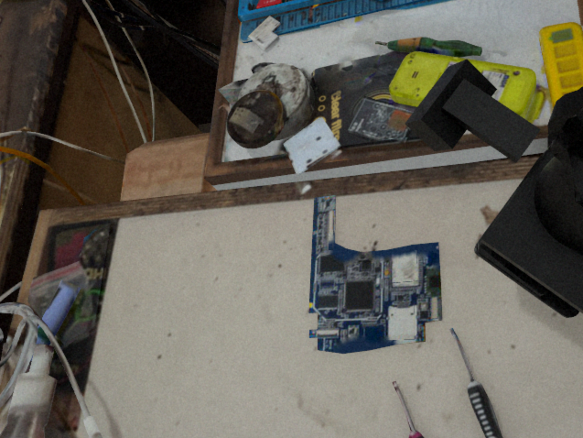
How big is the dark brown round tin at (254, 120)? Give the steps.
Actual size ≈ 5.2 cm
Opposite edges: (234, 141), (278, 97)
Apparent size = √((278 - 234)² + (141 - 97)²) = 62 px
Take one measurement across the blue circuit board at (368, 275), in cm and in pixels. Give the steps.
Actual size ≈ 10.1 cm
Opposite edges: (310, 273), (440, 279)
Apparent size = √((440 - 310)² + (279 - 273)²) = 130 px
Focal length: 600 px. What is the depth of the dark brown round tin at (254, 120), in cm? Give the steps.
Distance = focal length · actual size / apparent size = 600 · 5.2 / 62 = 50.3 cm
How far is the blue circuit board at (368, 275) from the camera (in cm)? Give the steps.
Distance = focal length · actual size / apparent size = 600 · 10.1 / 130 = 46.6 cm
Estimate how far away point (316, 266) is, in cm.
47.1
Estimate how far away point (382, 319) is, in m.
0.438
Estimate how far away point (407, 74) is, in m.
0.496
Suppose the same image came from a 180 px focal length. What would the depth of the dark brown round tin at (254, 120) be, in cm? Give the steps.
Distance = focal length · actual size / apparent size = 180 · 5.2 / 62 = 15.1 cm
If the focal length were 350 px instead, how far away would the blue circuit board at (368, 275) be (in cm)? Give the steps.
Distance = focal length · actual size / apparent size = 350 · 10.1 / 130 = 27.2 cm
